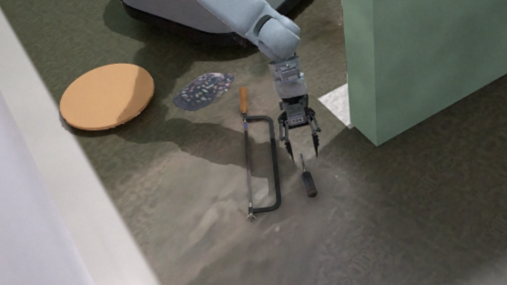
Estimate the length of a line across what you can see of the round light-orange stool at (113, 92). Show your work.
Actual size ≈ 29.0 cm
Edges: (63, 118), (150, 75)
Size in the image = sqrt((150 - 63)^2 + (118 - 75)^2) = 97 px
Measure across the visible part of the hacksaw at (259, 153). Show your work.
Actual size ≈ 8.3 cm
Edges: (245, 154), (276, 152)
Size in the image = sqrt((276 - 245)^2 + (154 - 152)^2) = 31 px
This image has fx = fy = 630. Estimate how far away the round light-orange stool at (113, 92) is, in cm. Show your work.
Depth = focal length * actual size / size in the image = 630 * 29.0 / 97 = 188.4 cm
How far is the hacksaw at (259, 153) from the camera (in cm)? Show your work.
Depth = focal length * actual size / size in the image = 630 * 8.3 / 31 = 168.7 cm
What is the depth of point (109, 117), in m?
1.851
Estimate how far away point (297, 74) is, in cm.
141.1
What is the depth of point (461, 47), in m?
1.596
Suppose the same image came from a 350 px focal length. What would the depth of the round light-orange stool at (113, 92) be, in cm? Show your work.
Depth = focal length * actual size / size in the image = 350 * 29.0 / 97 = 104.6 cm
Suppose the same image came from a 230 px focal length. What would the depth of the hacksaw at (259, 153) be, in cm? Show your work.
Depth = focal length * actual size / size in the image = 230 * 8.3 / 31 = 61.6 cm
